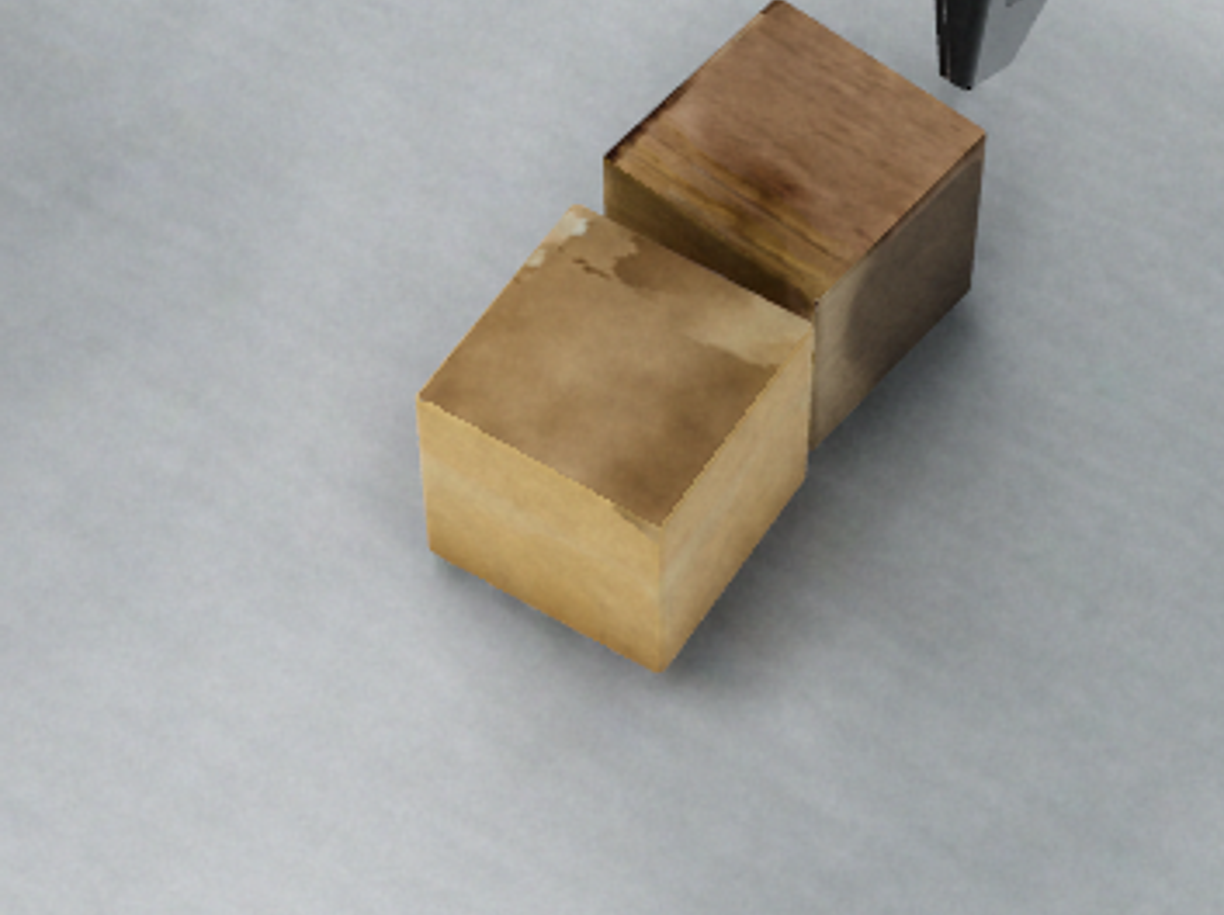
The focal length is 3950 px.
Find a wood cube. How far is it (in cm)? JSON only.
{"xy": [598, 393], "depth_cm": 39.0}
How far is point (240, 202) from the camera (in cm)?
43.6
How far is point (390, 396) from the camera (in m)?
0.423
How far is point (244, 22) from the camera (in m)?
0.452
